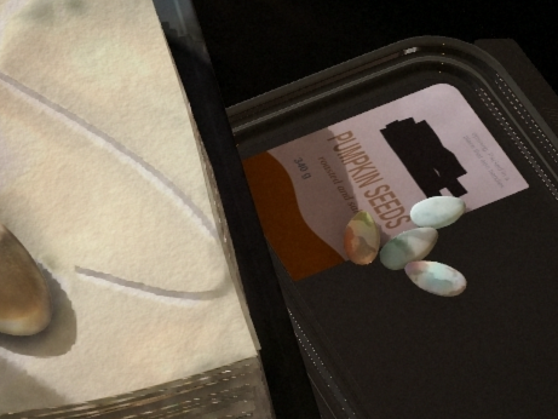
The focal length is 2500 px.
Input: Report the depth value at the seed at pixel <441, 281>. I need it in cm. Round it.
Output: ~81 cm
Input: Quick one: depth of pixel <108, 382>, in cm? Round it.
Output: ~69 cm
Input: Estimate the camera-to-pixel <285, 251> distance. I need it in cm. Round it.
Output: ~82 cm
